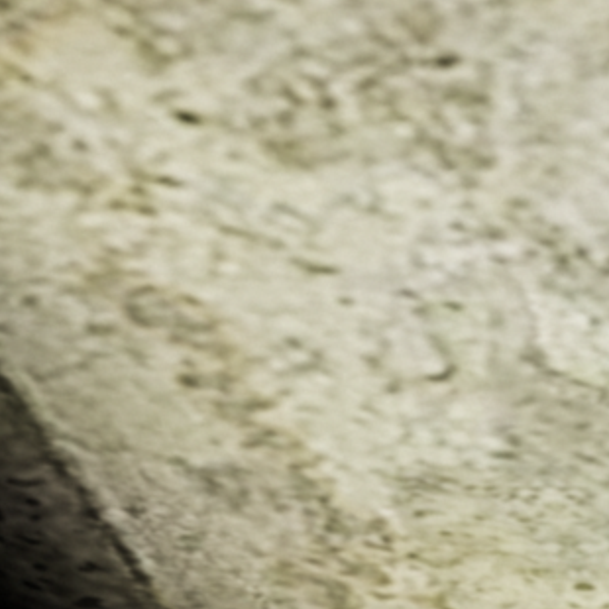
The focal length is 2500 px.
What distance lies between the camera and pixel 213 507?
34.11 inches

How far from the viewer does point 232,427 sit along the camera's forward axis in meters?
0.81

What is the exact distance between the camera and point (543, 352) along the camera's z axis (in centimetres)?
74.2

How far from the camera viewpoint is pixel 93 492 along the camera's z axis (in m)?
0.87

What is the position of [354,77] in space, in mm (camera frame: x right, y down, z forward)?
(13, -57, 627)

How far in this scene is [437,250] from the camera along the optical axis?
0.70 metres

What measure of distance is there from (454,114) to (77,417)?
0.23m

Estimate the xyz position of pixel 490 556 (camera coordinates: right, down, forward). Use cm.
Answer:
(6.5, 8.8, 87.6)

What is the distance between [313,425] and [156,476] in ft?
0.24

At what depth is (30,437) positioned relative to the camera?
2.734ft

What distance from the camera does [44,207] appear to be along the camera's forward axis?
70.1cm

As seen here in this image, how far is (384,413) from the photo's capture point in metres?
0.79

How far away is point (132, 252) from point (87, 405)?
10.4 centimetres

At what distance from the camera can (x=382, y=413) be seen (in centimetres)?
78.9

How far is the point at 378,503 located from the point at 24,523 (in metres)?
0.13

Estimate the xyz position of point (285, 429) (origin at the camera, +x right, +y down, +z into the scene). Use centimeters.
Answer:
(-0.6, 4.0, 80.6)
